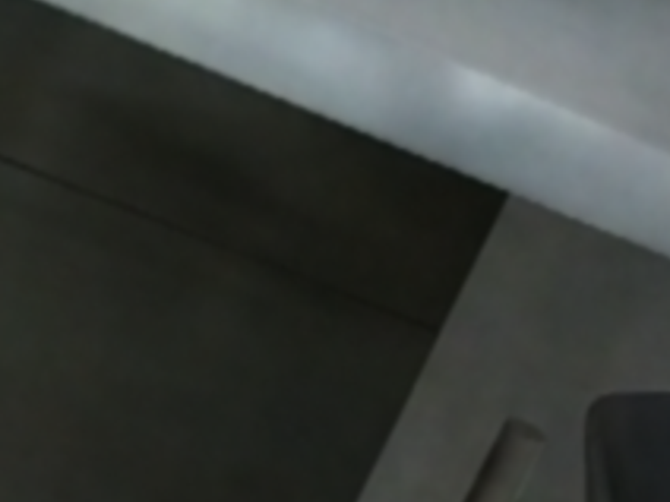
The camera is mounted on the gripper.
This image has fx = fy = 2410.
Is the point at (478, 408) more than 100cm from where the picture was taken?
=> No.
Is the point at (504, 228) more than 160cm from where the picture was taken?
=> No.
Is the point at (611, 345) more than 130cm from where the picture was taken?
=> No.
